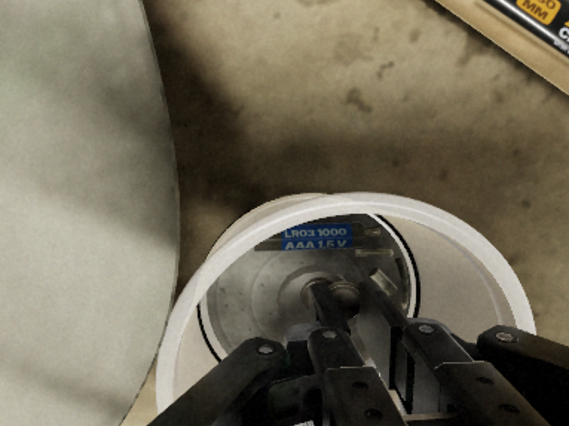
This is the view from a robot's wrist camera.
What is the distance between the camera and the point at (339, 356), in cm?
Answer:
11.4 centimetres
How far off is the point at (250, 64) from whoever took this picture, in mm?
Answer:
174 millimetres
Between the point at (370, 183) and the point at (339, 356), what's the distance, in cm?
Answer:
9.3 centimetres
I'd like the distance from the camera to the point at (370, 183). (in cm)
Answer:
19.0 centimetres
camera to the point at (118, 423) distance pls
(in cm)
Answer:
12.0 centimetres
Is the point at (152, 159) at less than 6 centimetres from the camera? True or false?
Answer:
false
